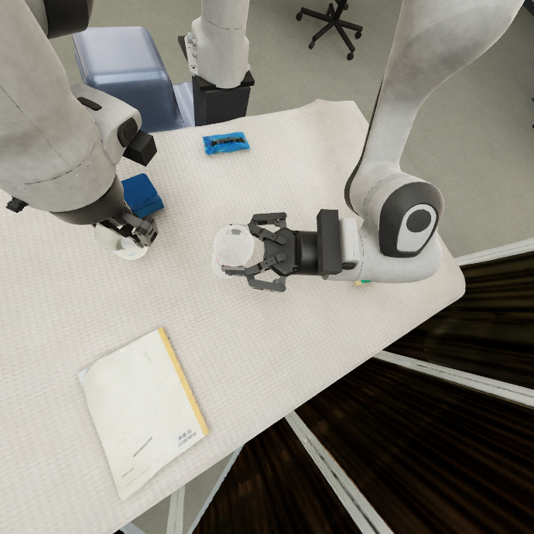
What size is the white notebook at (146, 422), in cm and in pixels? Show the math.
Real span ≈ 20.2 cm
Edge pixels: (114, 351), (165, 465)
Apparent span = sqrt((165 - 114)^2 + (465 - 351)^2) = 125 px
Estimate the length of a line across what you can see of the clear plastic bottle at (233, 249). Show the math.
Real span ≈ 6.1 cm
Edge pixels: (212, 248), (252, 251)
Apparent span = sqrt((252 - 212)^2 + (251 - 248)^2) = 40 px
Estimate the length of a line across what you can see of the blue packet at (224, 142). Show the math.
Real span ≈ 11.1 cm
Edge pixels: (204, 145), (246, 140)
Apparent span = sqrt((246 - 204)^2 + (145 - 140)^2) = 42 px
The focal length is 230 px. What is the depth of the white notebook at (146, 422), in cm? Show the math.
Distance = focal length * real span / apparent span = 230 * 20.2 / 125 = 37.2 cm
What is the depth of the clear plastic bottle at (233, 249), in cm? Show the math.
Distance = focal length * real span / apparent span = 230 * 6.1 / 40 = 35.1 cm
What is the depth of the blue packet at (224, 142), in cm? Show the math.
Distance = focal length * real span / apparent span = 230 * 11.1 / 42 = 60.8 cm
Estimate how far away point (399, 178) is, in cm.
33.0
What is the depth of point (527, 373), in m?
0.572
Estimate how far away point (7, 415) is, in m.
0.368
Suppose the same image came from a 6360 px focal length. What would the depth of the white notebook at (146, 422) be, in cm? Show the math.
Distance = focal length * real span / apparent span = 6360 * 20.2 / 125 = 1027.8 cm
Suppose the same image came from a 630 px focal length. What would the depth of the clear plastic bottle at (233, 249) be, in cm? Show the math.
Distance = focal length * real span / apparent span = 630 * 6.1 / 40 = 96.1 cm
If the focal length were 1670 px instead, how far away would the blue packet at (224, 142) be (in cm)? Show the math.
Distance = focal length * real span / apparent span = 1670 * 11.1 / 42 = 441.4 cm
